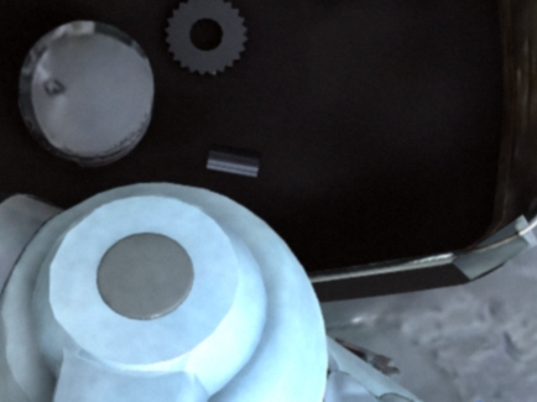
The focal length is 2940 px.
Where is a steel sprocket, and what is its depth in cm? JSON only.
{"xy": [182, 29], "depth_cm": 138.3}
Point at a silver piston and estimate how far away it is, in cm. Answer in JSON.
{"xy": [61, 74], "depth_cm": 134.7}
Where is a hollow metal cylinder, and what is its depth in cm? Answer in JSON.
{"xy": [217, 153], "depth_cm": 137.8}
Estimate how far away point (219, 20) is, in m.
1.384
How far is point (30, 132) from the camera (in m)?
1.365
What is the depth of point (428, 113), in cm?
138.6
